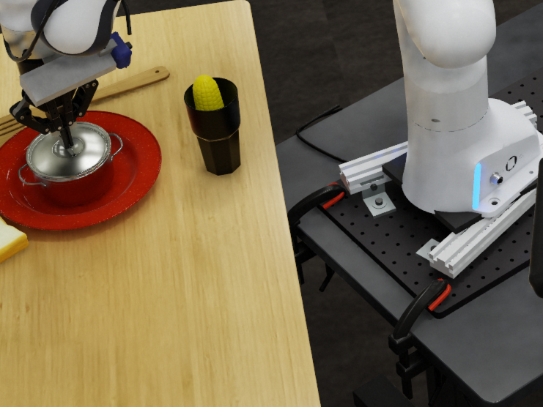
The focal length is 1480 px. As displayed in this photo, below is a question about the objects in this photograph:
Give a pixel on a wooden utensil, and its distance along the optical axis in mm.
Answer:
(157, 72), 2306 mm

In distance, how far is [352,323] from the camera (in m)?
2.999

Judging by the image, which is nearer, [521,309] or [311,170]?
[521,309]

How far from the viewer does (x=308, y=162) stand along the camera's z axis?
2261 millimetres

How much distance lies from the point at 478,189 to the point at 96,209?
0.530m

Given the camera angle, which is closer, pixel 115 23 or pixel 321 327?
pixel 115 23

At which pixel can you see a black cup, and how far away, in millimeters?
(221,140), 2063 millimeters

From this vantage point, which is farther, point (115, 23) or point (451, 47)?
point (115, 23)

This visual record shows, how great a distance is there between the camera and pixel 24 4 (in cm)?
187.4

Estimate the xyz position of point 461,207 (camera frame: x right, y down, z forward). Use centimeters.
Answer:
(26.1, 0.6, 203.2)

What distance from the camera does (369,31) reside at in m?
3.716

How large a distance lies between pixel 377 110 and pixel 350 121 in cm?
4.9

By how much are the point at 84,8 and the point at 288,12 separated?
207.7 centimetres

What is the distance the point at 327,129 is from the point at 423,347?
47.1 centimetres

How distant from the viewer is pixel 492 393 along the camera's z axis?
189.7 centimetres

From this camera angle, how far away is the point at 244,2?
2423mm

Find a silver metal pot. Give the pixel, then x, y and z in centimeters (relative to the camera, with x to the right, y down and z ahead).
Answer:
(91,189), at (-25.3, -2.0, 208.0)

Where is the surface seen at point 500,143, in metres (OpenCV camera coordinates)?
(0.311, -0.081, 2.011)

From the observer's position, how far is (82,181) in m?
2.063

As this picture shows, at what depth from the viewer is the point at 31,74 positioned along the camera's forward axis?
1899mm
